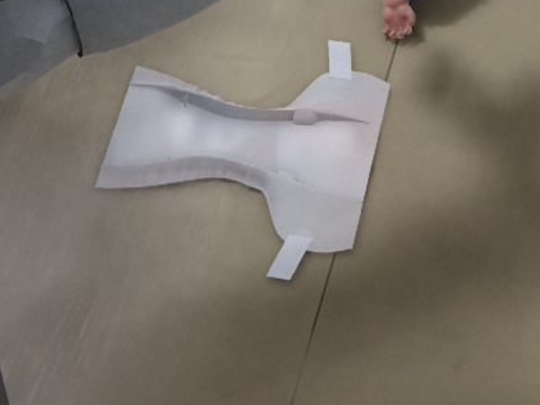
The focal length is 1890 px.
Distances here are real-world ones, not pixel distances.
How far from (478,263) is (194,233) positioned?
0.937ft

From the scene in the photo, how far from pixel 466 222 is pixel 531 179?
8.7 cm

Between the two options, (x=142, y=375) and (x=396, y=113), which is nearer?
(x=142, y=375)

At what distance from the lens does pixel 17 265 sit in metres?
1.887

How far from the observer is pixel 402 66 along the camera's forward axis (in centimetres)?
203.4

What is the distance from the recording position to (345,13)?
2.084 metres

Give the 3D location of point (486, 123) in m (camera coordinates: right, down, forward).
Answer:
(0.227, -0.083, 1.984)

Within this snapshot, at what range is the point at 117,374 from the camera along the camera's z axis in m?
1.806

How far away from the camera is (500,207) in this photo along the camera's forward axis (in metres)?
1.916

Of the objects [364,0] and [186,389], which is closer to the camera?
[186,389]

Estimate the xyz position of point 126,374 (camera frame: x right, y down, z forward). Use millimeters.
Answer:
(-138, 165, 1806)

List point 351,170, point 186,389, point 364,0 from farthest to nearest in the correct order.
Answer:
1. point 364,0
2. point 351,170
3. point 186,389

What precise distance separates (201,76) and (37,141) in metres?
0.192

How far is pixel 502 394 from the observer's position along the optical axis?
5.847 ft

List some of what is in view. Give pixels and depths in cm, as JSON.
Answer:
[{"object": "white diaper", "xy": [334, 150], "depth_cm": 195.8}]

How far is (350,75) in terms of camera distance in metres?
2.023

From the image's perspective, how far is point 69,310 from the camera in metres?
1.852

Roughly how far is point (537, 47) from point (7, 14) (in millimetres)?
660
